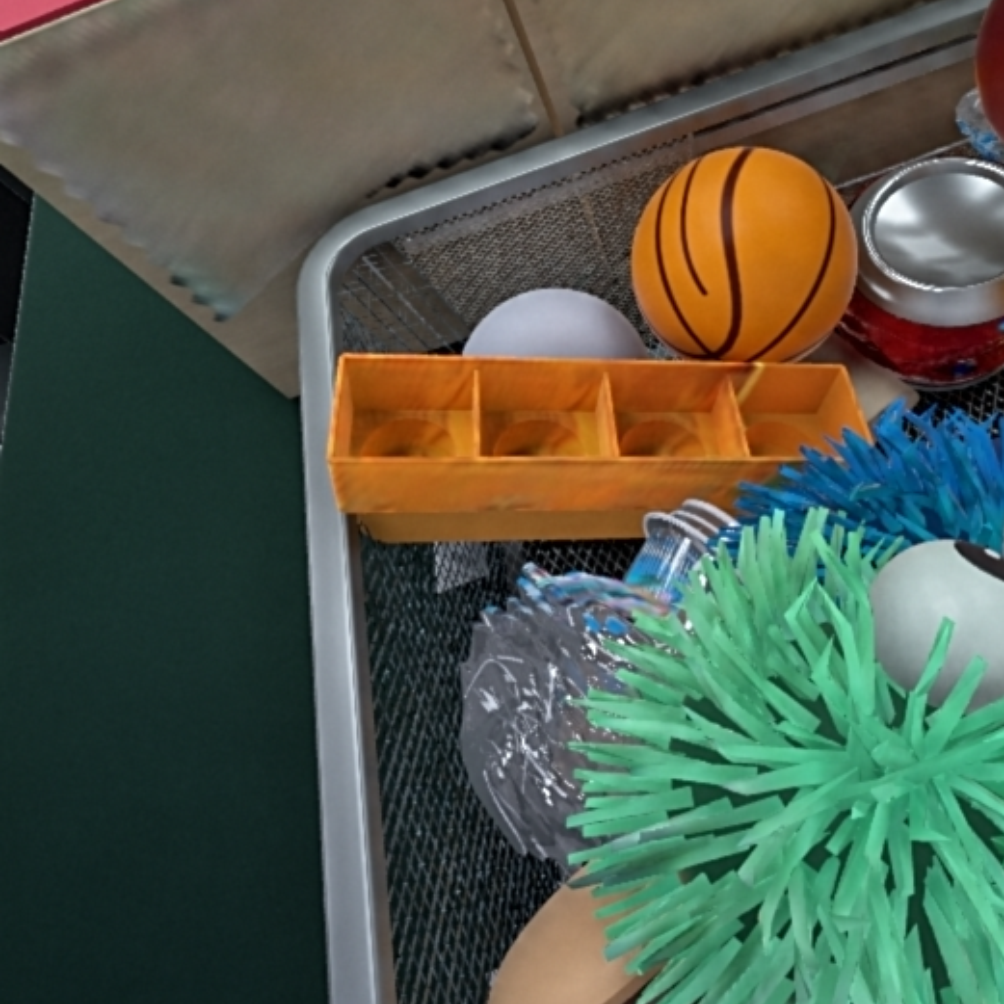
### How wide is the orange toy basketball at column 719, row 270, so I know how far to open the claw? I need it in m. Leave out the unit.
0.056

### How far into the scene is the orange toy basketball at column 719, row 270, counting from the camera? I need it in m. Leave out the unit.
0.193

